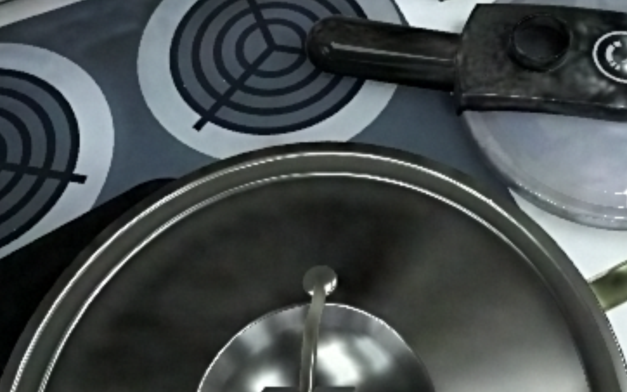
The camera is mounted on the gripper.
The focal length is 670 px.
[request] What's the camera's distance to point (x=44, y=247)?
[reply] ~18.3 centimetres
[request] camera to point (x=376, y=63) longer than camera to point (x=305, y=219)? (yes/no)
[reply] Yes
[request] Would point (x=208, y=238) be farther from the viewpoint than point (x=264, y=85)? (yes/no)
[reply] No
